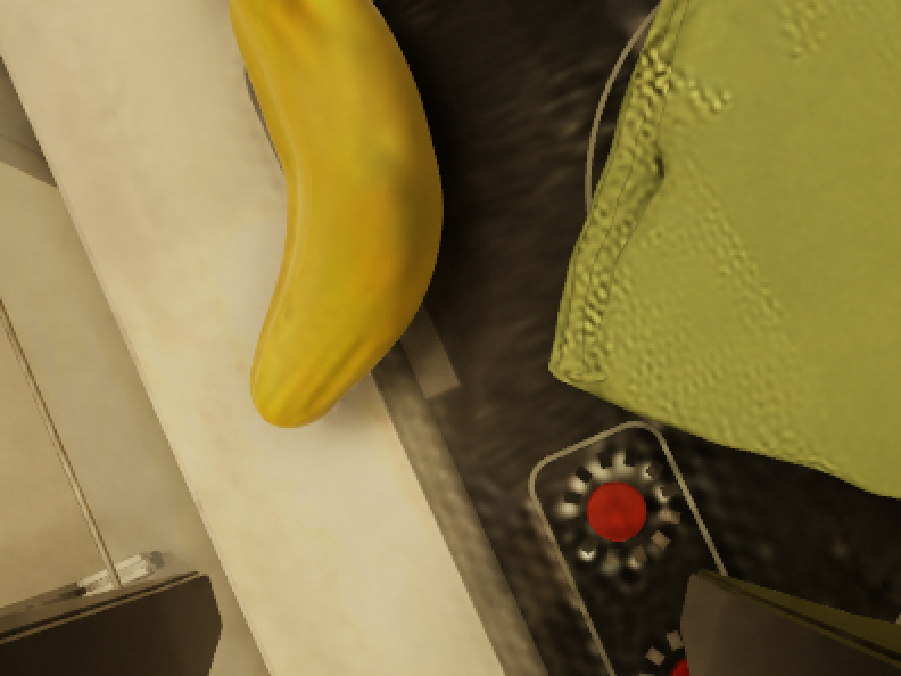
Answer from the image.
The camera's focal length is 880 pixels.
- If I wanted my jaws lined up with the yellow banana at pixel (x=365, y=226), how far would I slide sideways? (in centimetres) Positive means right.
= -1.6
- Does the extended centerline of the gripper come within 3 cm of the spot at pixel (x=874, y=376)? Write 1 for yes and 0 for no.
= 0
- How far forward of the tool tip is the spot at pixel (x=874, y=376), along the tool axis? (in centimetres)
= 5.2
- Left of the end effector or right of it, where's the spot at pixel (x=770, y=531)?
= right
- In image terms, is the spot at pixel (x=622, y=192) left of the end effector? Write 1 for yes and 0 for no.
= 0
- How far off is the yellow banana from whoever took this picture? (in centimetres)
= 15.2
